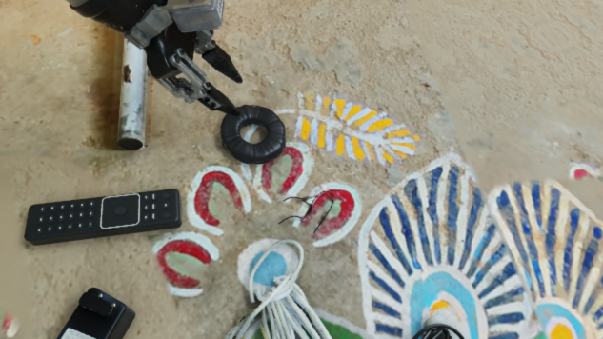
1. How far into the scene is the black adapter located at (89, 326), counting from the camera? (in mm) Number only.
402
2. which is deeper the surface at (268, 130) or the surface at (119, 319)
surface at (268, 130)
3. Estimate the camera's range to the long cylinder located at (135, 133). (in mm) Number only.
524
4. What is the range offset of the black remote located at (121, 221) behind the surface at (212, 1)? (in mm) Number only.
76
5. What's the extra depth of the surface at (34, 211) beyond the surface at (126, 36)? (in mm) Number only.
71
6. the surface at (225, 106) further than 200 millimetres from cam
Reply YES or NO.
YES
7. Give me the depth of the surface at (425, 336). (in mm) Number only.
414
